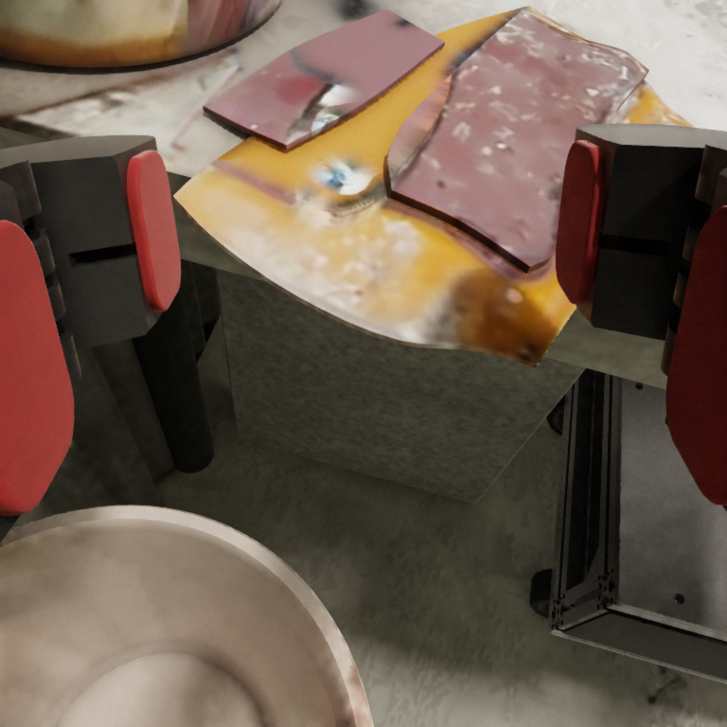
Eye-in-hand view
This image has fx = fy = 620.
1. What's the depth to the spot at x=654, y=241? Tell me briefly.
Approximately 12.6 centimetres.
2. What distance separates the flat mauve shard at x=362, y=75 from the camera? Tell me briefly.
Somewhere near 25.3 centimetres.
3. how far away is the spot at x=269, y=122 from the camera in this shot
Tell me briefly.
Somewhere near 23.1 centimetres.
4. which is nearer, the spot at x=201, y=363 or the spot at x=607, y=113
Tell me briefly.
the spot at x=607, y=113
